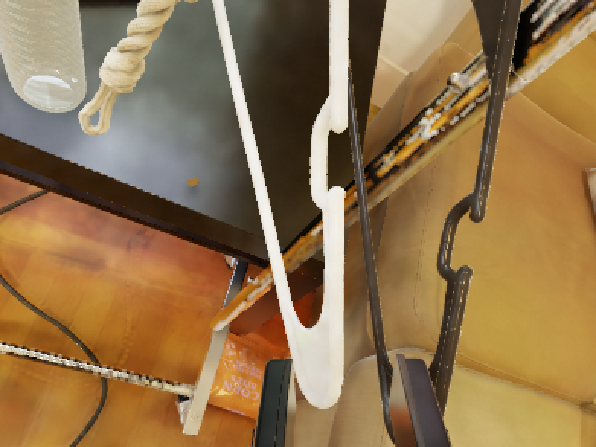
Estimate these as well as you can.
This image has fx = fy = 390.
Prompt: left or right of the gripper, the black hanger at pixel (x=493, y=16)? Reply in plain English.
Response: To line up with the black hanger at pixel (x=493, y=16), the gripper must shift right.

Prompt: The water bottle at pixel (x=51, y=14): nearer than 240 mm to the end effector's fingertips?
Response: No

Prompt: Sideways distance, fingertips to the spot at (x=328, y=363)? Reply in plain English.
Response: Measured sideways from the fingers, the position of the spot at (x=328, y=363) is 4 mm left.

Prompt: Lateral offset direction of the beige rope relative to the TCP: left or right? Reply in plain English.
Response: Relative to my fingers, the beige rope is on my left.

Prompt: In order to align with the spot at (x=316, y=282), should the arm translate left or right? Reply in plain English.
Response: To line up with the spot at (x=316, y=282), the gripper must shift left.

